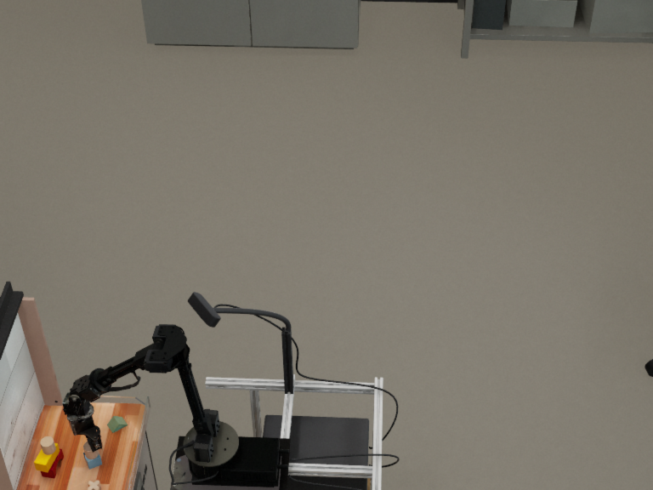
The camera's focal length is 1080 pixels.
distance from camera to the yellow block near x=45, y=463? Measure in m. Return JSON.
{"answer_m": 2.34}
What margin of depth does point x=138, y=485 have over point x=167, y=340? Measure in m. Return JSON.
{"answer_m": 0.37}
How far is point x=33, y=456 away from the yellow block near x=45, y=463? Measure in m. Return JSON.
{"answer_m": 0.10}
